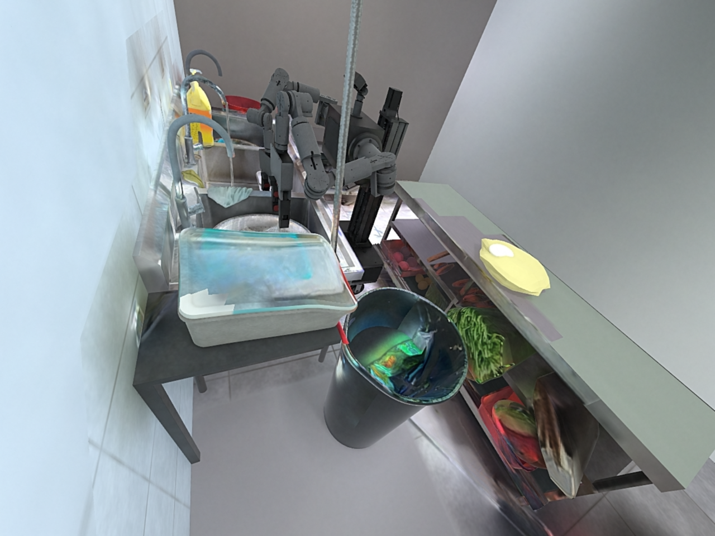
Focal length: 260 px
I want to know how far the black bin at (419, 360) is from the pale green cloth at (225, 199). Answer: 114.3 centimetres
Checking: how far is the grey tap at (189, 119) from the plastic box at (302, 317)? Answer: 67.0 centimetres
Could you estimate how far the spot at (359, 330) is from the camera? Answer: 115.6 centimetres
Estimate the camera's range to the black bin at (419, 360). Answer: 110.8 centimetres
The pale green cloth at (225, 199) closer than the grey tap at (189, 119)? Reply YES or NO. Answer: NO
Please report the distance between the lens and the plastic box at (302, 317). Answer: 70.9 centimetres
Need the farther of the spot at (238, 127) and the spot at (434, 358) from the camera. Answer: the spot at (238, 127)
